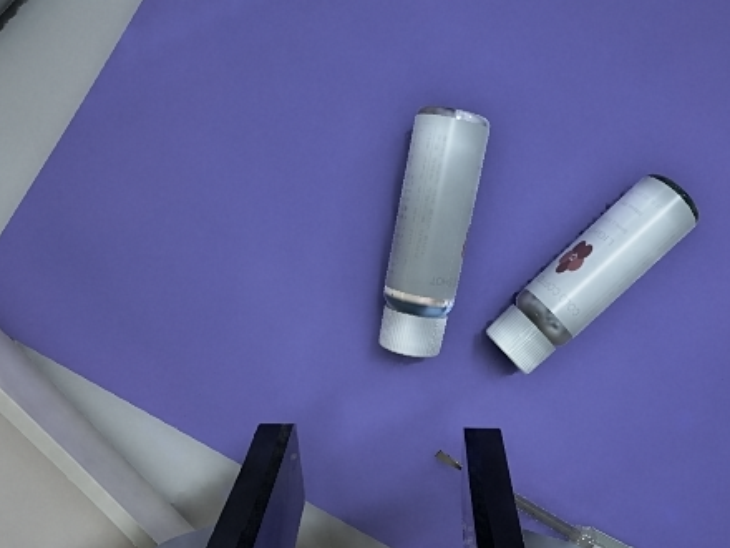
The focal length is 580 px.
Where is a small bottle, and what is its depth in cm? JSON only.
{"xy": [452, 201], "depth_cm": 17.7}
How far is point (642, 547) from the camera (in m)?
0.24
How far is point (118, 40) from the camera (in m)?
0.18
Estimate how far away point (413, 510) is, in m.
0.23
